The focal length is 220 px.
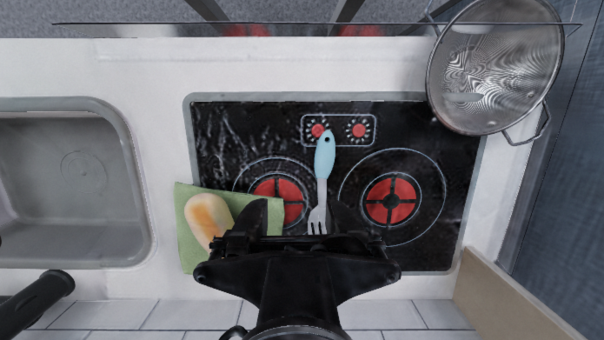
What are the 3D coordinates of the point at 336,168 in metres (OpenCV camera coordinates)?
(0.033, -0.002, 0.211)

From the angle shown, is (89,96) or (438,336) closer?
(89,96)

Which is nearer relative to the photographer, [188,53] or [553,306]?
[188,53]

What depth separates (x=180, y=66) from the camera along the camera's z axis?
18.4 centimetres

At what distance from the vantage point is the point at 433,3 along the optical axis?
28.48 inches

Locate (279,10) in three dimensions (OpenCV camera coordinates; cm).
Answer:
(-7.8, -54.1, 71.5)

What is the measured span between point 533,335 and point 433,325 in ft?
0.263

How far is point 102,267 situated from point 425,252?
0.354 m

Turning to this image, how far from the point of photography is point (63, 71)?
18.3cm

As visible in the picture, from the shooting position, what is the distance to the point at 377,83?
0.193m

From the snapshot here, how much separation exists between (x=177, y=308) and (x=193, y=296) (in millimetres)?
18

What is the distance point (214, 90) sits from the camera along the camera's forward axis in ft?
0.627

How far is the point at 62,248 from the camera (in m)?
0.250

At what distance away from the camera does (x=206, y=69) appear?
18.6 cm

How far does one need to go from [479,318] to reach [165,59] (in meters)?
0.387

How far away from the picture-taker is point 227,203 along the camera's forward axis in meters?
0.212

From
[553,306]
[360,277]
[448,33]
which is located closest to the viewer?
[360,277]
